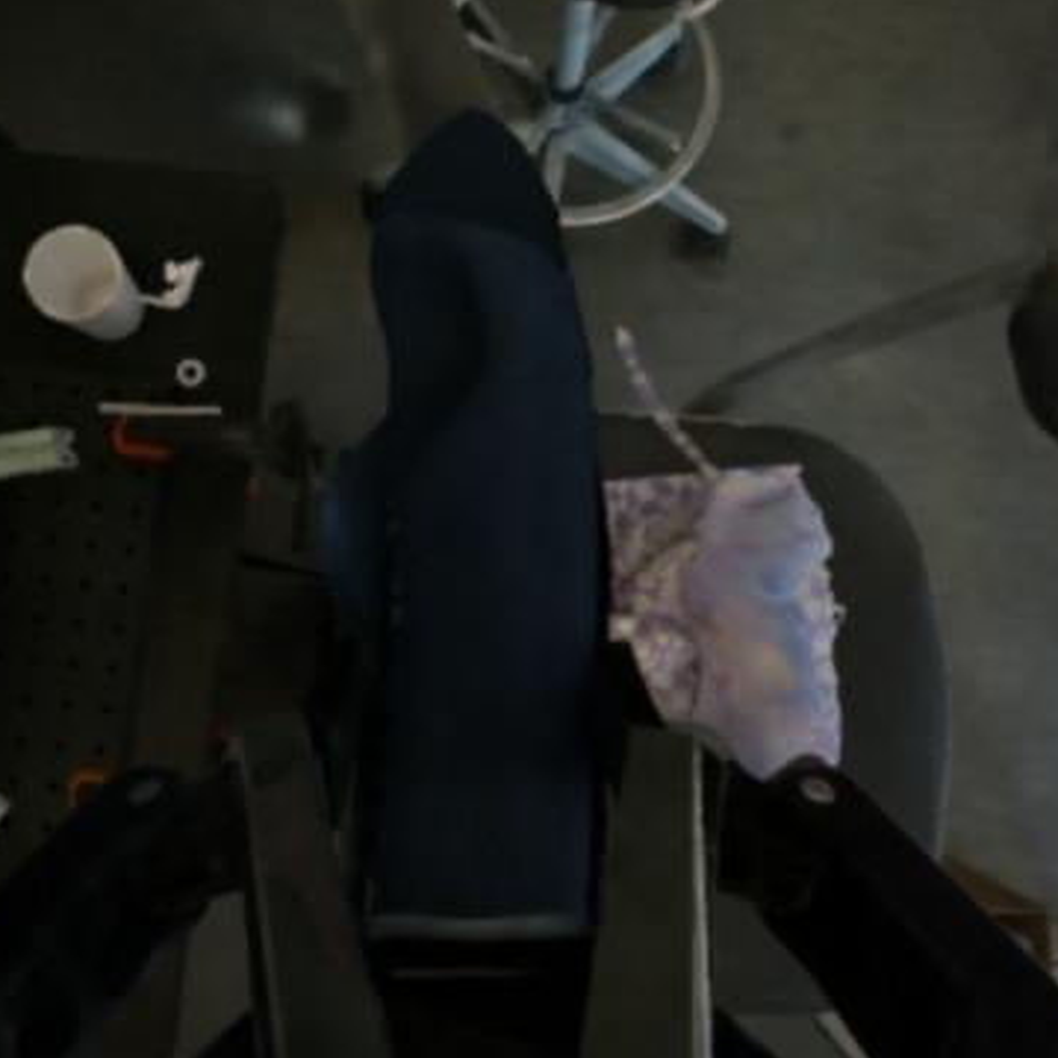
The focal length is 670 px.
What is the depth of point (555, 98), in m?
1.132
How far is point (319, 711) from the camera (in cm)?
12.5
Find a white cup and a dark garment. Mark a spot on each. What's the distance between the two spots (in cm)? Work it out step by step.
White cup: pixel (72, 263), depth ≈ 43.4 cm
Dark garment: pixel (475, 573), depth ≈ 13.2 cm
Gap across the image ≈ 32.7 cm
Depth gap = 43.4 - 13.2 = 30.2 cm
Distance = √(gap across the image² + depth gap²) = √(32.7² + 30.2²) = 44.5 cm
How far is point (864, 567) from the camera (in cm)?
55.0
